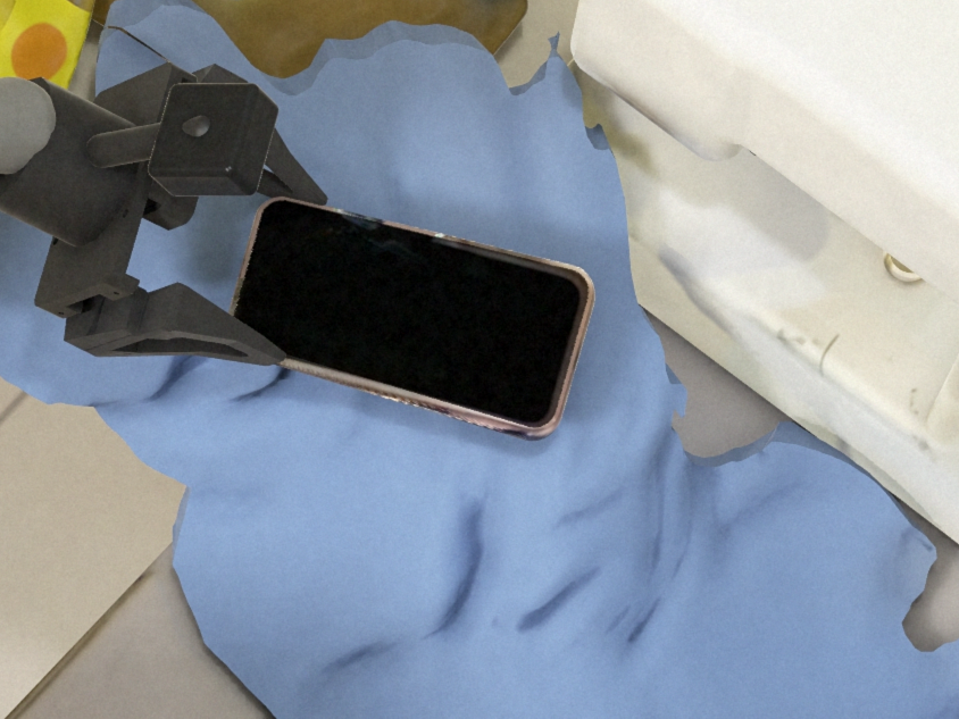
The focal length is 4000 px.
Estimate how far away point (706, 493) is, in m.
1.79
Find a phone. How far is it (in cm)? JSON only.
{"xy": [520, 361], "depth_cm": 171.0}
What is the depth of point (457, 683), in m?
1.76
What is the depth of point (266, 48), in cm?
186.8
